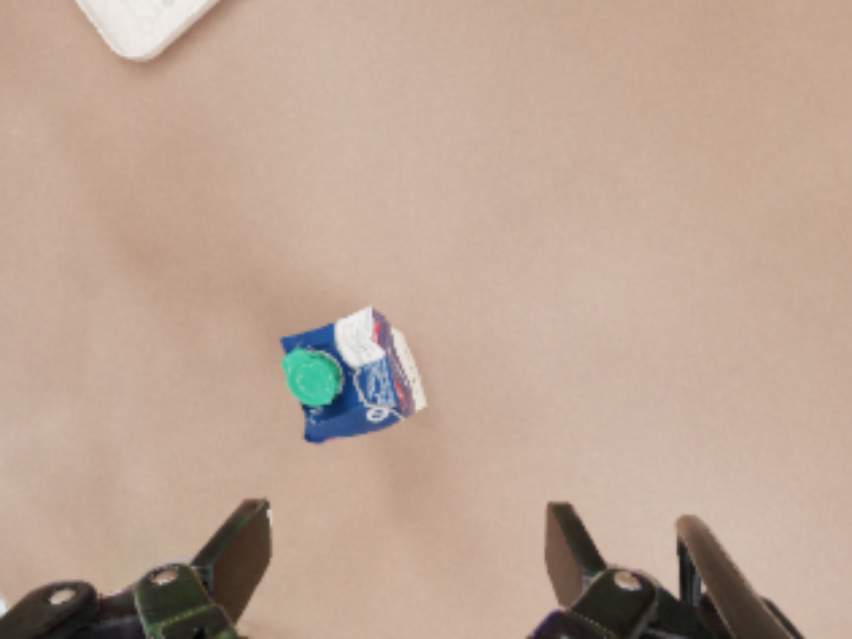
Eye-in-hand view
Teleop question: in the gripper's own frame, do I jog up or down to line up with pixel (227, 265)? Up
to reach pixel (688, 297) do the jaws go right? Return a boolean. True
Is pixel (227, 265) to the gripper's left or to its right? Left
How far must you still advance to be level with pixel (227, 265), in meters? 0.361 meters
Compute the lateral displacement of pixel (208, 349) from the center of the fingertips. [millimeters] Left 236 millimeters
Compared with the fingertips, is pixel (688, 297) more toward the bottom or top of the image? Top
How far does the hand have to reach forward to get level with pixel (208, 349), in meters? 0.345 meters
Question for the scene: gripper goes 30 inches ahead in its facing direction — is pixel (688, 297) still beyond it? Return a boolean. False
